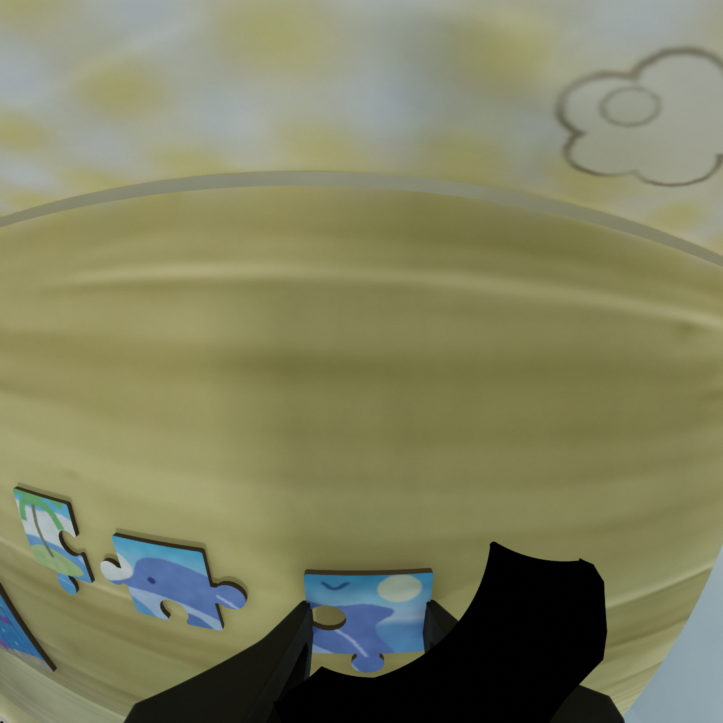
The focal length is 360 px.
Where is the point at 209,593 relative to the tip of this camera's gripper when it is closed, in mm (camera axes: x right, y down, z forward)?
(-57, -2, 3)

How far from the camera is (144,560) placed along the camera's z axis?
0.337 ft

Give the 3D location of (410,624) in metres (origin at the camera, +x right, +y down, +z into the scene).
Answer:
(0.017, 0.088, 0.098)

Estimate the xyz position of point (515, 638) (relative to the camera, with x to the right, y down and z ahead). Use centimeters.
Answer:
(0.7, 1.2, 1.2)

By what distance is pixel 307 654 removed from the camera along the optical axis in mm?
85

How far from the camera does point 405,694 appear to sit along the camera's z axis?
0.037 ft

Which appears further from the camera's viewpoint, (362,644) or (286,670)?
(362,644)

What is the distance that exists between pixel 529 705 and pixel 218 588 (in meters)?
0.128

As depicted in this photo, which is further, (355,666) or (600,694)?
(355,666)

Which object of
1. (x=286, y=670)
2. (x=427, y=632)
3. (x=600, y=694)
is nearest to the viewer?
(x=600, y=694)

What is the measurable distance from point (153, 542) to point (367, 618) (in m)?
0.079

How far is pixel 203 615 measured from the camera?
105 millimetres

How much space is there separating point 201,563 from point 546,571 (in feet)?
0.411

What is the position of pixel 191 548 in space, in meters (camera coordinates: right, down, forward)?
(-0.058, 0.064, 0.104)

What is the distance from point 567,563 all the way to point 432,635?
10.2 cm

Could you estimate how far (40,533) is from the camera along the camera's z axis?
10.2 cm

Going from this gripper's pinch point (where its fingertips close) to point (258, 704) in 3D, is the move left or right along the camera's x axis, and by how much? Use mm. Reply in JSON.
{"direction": "left", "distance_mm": 21}

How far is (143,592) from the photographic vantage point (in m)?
0.104

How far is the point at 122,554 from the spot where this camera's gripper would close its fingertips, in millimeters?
94

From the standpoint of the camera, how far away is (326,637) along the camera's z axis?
0.324 feet

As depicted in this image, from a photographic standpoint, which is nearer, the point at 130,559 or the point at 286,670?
the point at 286,670

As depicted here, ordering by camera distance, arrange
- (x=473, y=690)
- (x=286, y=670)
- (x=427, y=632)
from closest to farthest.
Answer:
(x=473, y=690) < (x=286, y=670) < (x=427, y=632)

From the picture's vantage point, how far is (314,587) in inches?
3.81

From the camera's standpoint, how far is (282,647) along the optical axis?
6.5 centimetres

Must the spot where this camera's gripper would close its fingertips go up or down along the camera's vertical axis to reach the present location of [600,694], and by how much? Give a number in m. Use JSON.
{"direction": "up", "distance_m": 0.027}

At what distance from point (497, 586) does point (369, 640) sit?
0.121 m
